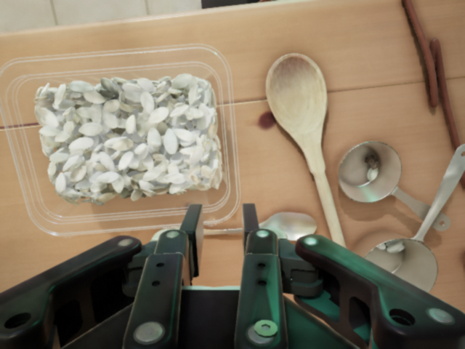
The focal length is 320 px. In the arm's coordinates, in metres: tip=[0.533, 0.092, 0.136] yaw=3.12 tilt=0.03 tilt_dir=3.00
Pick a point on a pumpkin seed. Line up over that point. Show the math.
Pumpkin seed: pixel (94, 128)
Where the gripper would land: (222, 167)
Offset right in the picture ≈ -0.107 m
Offset up in the picture ≈ 0.035 m
Picture right, in the arm's axes = (cos(yaw), sin(yaw)) = (cos(3.12), sin(3.12)) = (-1.000, 0.022)
Picture up, in the arm's axes = (-sin(yaw), cos(yaw)) = (-0.022, -1.000)
Move = offset right × picture right + offset up × picture up = -0.107 × (-1.000, 0.022) + 0.035 × (-0.022, -1.000) = (0.106, -0.037) m
New position = tip + move = (0.533, 0.092) + (0.106, -0.037) = (0.639, 0.055) m
Distance to move = √(0.106² + (-0.037)²) = 0.112 m
Lined up before the move (within 0.02 m)? 0.112 ≥ 0.02, so no
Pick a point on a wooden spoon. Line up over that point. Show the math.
Wooden spoon: pixel (306, 109)
Where the gripper would land: (222, 167)
Offset right in the picture ≈ 0.081 m
Offset up in the picture ≈ 0.047 m
Picture right, in the arm's axes = (cos(yaw), sin(yaw)) = (cos(3.12), sin(3.12)) = (-1.000, 0.022)
Picture up, in the arm's axes = (-sin(yaw), cos(yaw)) = (-0.022, -1.000)
Move = offset right × picture right + offset up × picture up = 0.081 × (-1.000, 0.022) + 0.047 × (-0.022, -1.000) = (-0.082, -0.045) m
New position = tip + move = (0.533, 0.092) + (-0.082, -0.045) = (0.451, 0.047) m
Distance to move = √((-0.082)² + (-0.045)²) = 0.094 m
Lined up before the move (within 0.02 m)? 0.094 ≥ 0.02, so no
